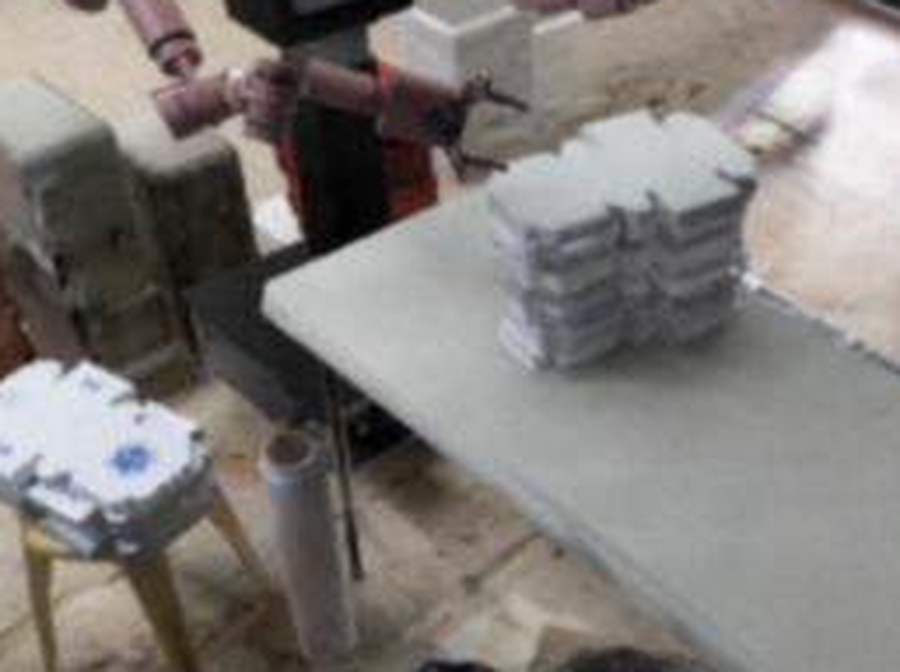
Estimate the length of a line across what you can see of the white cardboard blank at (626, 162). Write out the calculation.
Physical size ≈ 39.1 cm
Endpoints: (487, 179), (741, 149)
Size in pixels = √((741 - 487)² + (179 - 149)²) = 256 px
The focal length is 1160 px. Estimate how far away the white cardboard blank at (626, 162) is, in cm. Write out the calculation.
Distance = focal length · physical size / size in pixels = 1160 · 39.1 / 256 = 177.2 cm
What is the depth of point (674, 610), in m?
1.49
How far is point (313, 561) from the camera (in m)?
2.07
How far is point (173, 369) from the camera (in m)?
2.74
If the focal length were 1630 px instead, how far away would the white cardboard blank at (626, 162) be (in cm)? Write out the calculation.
Distance = focal length · physical size / size in pixels = 1630 · 39.1 / 256 = 249.0 cm
